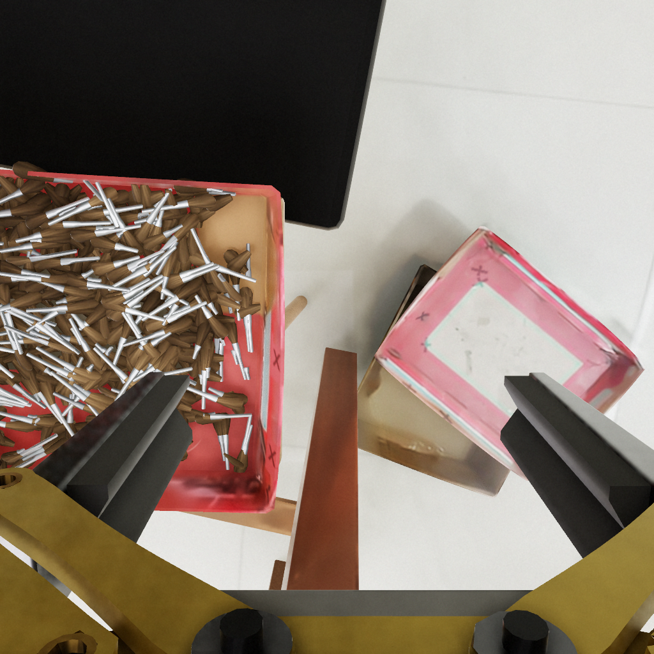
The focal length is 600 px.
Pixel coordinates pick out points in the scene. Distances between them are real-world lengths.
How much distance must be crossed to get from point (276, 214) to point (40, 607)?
1.048 ft

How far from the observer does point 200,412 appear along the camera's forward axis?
445mm

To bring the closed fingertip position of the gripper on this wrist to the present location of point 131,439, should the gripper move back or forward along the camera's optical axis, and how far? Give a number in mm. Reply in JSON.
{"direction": "back", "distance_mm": 66}

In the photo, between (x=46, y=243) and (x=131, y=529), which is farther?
(x=46, y=243)

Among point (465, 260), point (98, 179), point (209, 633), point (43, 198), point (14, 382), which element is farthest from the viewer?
point (465, 260)

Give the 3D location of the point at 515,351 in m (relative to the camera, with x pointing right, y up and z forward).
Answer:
(0.282, -0.037, 0.897)

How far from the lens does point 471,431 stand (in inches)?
35.49

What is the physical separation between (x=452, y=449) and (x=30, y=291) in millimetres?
778

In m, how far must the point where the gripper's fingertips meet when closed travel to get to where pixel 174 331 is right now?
0.251

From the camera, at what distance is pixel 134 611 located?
6.9 cm

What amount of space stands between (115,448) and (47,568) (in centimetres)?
4.4

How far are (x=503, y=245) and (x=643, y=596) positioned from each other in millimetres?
806

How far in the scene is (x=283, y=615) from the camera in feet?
0.245

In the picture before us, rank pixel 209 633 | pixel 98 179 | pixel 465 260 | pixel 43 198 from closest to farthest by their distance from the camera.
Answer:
pixel 209 633 → pixel 98 179 → pixel 43 198 → pixel 465 260

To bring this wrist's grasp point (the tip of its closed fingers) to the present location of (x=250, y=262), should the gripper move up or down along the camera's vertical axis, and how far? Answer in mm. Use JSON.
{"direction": "up", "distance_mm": 65}

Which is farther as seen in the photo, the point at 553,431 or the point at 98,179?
the point at 98,179

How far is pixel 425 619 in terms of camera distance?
74 millimetres

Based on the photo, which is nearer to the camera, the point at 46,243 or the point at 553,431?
the point at 553,431

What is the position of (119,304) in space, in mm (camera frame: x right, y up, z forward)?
(-143, 16, 412)

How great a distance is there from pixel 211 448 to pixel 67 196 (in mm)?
211

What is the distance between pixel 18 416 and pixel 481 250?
64.2 centimetres

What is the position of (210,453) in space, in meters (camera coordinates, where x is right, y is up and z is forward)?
(-0.091, -0.099, 0.467)

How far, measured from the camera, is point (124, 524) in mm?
124

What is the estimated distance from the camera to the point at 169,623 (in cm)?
6.7

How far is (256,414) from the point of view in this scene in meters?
0.454

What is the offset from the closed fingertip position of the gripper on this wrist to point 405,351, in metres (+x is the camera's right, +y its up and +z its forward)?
(0.113, -0.017, 0.708)

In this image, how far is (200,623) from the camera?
0.067 metres
